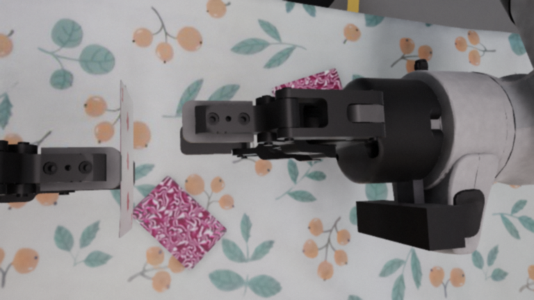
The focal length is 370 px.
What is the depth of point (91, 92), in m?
0.390
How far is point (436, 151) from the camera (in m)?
0.241
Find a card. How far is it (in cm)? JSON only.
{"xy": [127, 137], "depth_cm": 23.0}
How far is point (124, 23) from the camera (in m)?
0.405
